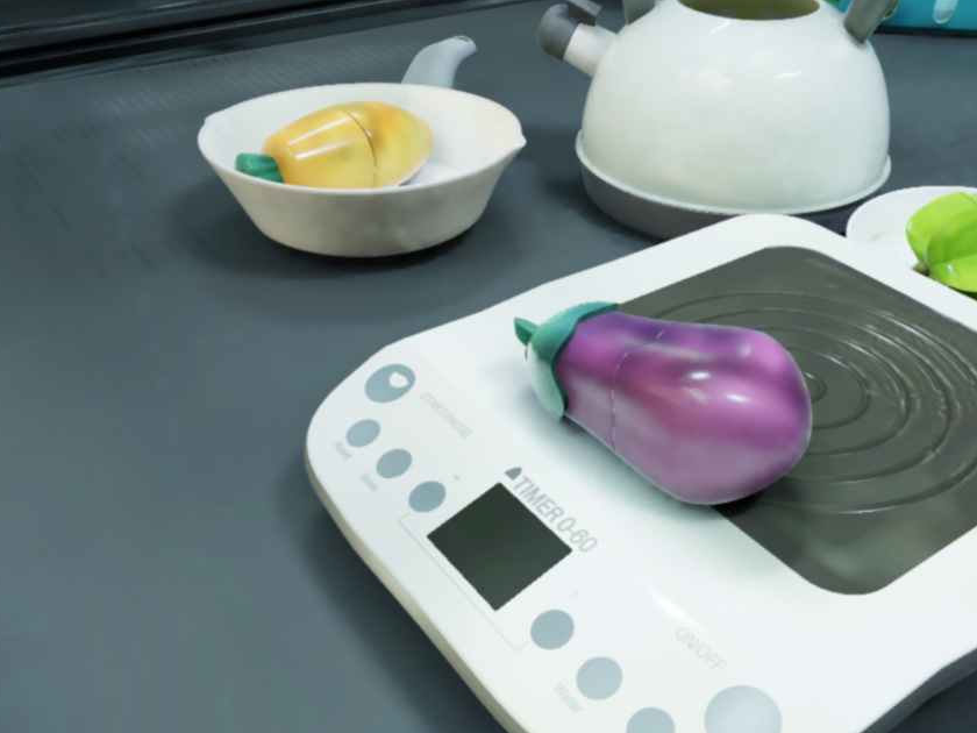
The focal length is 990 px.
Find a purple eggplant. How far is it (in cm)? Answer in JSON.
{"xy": [708, 399], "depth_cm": 19.4}
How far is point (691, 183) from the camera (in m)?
0.360
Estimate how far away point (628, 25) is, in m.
0.380
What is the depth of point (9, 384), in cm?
30.4
